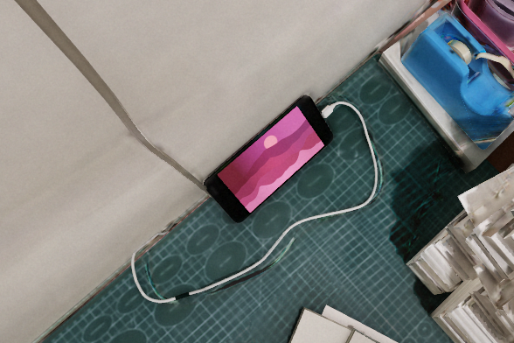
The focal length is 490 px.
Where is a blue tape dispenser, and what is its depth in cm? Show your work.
Location: (447, 45)
Opposite edges: (424, 29), (512, 123)
Span in the image = sqrt((512 - 424)^2 + (123 - 29)^2) = 129 px
Real span ≈ 14.9 cm
Depth = focal length * real span / span in the image = 490 * 14.9 / 129 = 56.6 cm
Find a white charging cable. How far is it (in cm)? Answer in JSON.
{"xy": [329, 110], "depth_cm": 61.8}
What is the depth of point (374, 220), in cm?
62.9
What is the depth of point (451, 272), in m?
0.516
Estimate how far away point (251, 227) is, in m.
0.616
